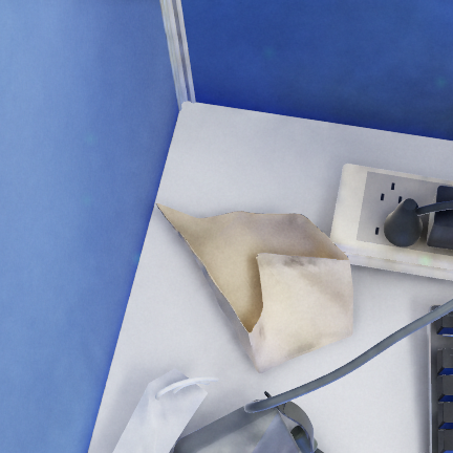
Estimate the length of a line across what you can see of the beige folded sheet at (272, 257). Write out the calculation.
Actual size: about 9.2 cm
Edge pixels: (213, 294), (320, 229)
Apparent size = sqrt((320 - 213)^2 + (294 - 229)^2) = 125 px
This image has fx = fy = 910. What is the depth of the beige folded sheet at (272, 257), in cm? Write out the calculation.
Distance from the camera = focal length * actual size / apparent size = 910 * 9.2 / 125 = 67.0 cm
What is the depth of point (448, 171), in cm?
76.9
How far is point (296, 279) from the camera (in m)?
0.687
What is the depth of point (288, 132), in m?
0.778
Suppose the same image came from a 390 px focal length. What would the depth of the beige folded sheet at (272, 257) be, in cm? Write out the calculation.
Distance from the camera = focal length * actual size / apparent size = 390 * 9.2 / 125 = 28.7 cm
